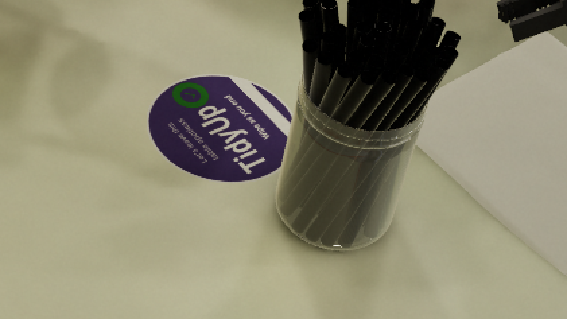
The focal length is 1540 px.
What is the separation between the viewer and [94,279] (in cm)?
112.9

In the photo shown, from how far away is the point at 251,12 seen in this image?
1365mm

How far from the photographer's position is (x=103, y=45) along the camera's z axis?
4.282 feet

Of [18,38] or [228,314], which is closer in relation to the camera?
[228,314]

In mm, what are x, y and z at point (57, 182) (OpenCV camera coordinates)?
(-174, 18, 1189)

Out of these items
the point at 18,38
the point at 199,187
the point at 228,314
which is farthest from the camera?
the point at 18,38

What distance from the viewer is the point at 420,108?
1.096m

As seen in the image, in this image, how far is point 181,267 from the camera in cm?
115.0

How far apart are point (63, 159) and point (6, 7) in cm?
18.4

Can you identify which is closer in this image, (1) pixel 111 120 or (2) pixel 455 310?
(2) pixel 455 310

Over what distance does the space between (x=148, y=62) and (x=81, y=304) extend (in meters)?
0.267

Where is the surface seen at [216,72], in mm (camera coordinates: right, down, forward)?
(-57, -74, 1304)

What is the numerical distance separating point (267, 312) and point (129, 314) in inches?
3.96

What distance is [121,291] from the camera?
1.125 meters

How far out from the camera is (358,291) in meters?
1.161

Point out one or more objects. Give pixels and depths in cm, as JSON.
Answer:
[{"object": "black straw", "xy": [362, 82], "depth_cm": 103.8}, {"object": "clear jar", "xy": [340, 201], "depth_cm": 113.8}]

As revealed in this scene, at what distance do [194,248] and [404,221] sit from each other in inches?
6.77

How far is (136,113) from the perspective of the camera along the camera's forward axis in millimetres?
1254
